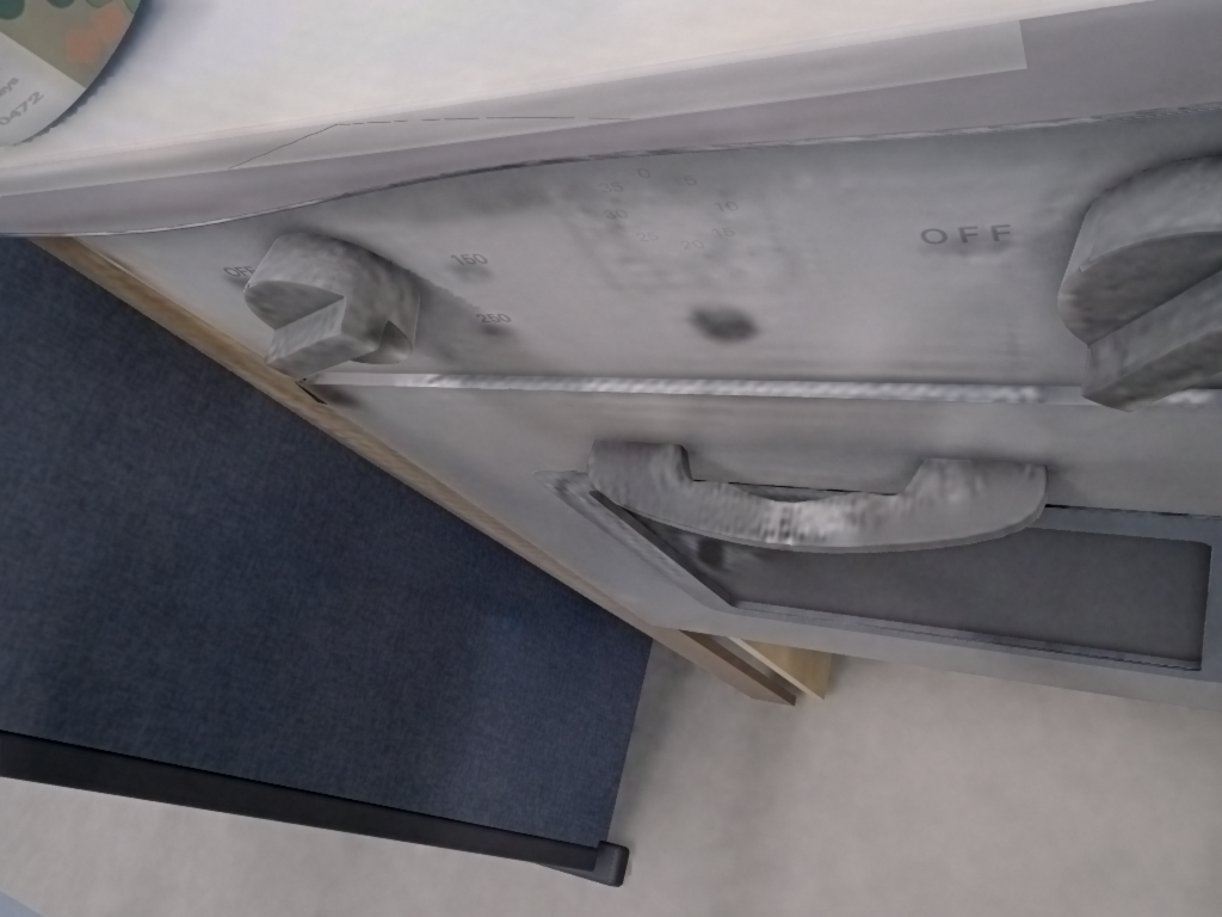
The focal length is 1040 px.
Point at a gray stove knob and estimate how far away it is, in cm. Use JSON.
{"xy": [343, 313], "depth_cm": 23.2}
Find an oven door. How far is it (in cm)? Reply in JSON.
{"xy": [1062, 579], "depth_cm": 34.2}
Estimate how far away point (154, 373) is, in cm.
48.1
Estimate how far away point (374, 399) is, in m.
0.329
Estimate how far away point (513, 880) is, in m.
0.842
